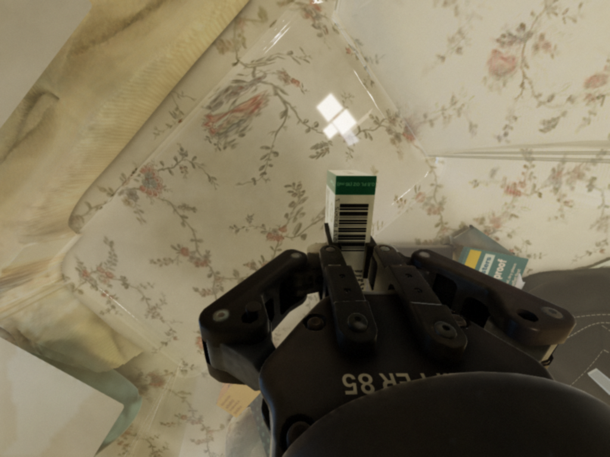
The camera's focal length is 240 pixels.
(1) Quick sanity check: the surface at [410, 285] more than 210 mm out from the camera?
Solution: no
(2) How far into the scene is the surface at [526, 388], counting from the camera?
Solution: roughly 36 mm
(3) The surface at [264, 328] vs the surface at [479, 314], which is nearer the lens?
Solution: the surface at [264, 328]
